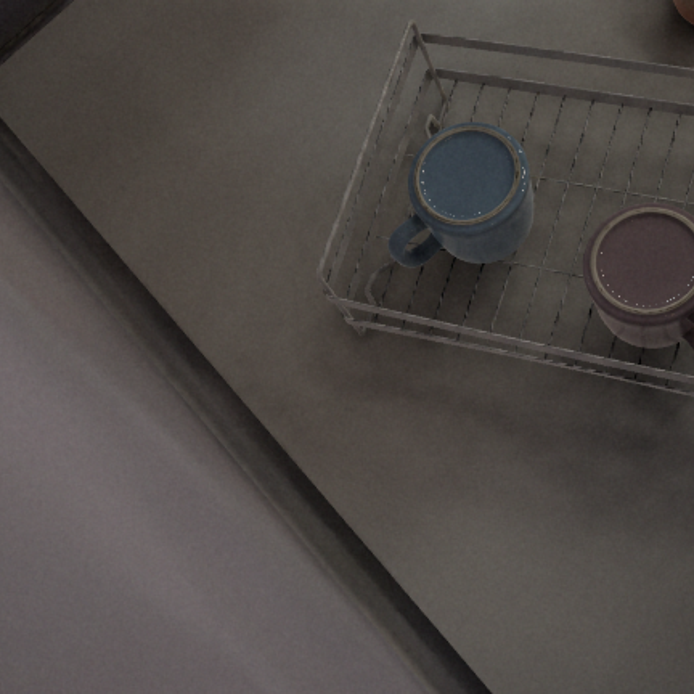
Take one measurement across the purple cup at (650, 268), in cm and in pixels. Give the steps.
Actual size ≈ 12.1 cm
Edges: (639, 204), (664, 346)
Size in the image = √((664 − 639)² + (346 − 204)²) = 144 px
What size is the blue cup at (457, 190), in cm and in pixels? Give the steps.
Actual size ≈ 11.7 cm
Edges: (454, 125), (462, 260)
Size in the image = √((462 − 454)² + (260 − 125)²) = 135 px
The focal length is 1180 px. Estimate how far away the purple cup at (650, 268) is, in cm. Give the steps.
Distance = focal length × actual size / size in the image = 1180 × 12.1 / 144 = 99.2 cm
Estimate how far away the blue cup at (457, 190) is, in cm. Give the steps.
Distance = focal length × actual size / size in the image = 1180 × 11.7 / 135 = 102.3 cm
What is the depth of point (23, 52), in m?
1.310
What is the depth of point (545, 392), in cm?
105.0
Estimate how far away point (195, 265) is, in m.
1.173
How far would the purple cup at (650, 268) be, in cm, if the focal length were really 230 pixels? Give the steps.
Distance = focal length × actual size / size in the image = 230 × 12.1 / 144 = 19.3 cm
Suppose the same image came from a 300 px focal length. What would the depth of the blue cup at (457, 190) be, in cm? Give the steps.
Distance = focal length × actual size / size in the image = 300 × 11.7 / 135 = 26.0 cm
